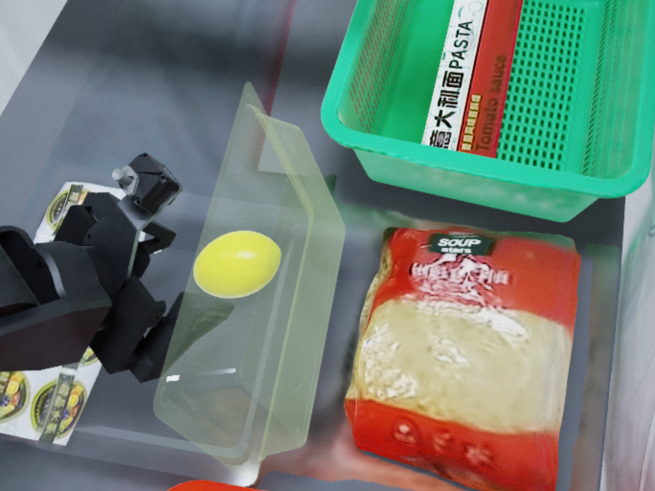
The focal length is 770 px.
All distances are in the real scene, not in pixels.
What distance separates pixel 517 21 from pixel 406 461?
1.342ft

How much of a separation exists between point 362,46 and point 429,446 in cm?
33.8

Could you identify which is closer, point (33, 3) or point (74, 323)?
point (74, 323)

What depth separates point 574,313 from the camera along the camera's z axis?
626 millimetres

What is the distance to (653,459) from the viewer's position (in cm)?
51.3

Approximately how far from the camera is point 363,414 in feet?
1.904

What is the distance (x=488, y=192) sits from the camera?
2.149ft

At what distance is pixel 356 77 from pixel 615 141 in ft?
0.728

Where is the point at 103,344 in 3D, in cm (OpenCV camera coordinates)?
(-14.7, 6.5, 50.2)

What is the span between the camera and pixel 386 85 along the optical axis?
2.410ft

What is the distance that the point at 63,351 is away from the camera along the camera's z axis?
0.465 metres

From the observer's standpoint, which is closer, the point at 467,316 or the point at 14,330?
the point at 14,330

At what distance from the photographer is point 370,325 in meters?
0.607

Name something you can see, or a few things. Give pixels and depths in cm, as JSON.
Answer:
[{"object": "red pasta bag", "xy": [426, 388], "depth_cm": 57.5}]

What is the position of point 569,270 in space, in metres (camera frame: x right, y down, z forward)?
(0.202, 0.021, 0.642)

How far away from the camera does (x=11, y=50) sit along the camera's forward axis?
124.5cm

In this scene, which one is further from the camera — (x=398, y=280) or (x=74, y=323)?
(x=398, y=280)

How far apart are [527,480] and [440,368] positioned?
101mm
